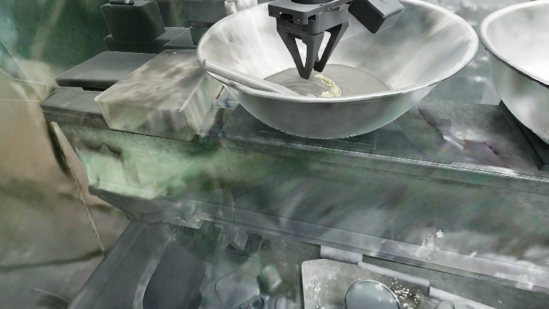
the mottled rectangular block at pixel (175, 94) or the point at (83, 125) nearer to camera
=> The mottled rectangular block at pixel (175, 94)
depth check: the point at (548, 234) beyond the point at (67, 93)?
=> No
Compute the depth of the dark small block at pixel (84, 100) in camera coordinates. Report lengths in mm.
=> 442 mm
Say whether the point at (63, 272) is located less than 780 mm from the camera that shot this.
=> No
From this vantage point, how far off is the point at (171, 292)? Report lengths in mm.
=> 700 mm
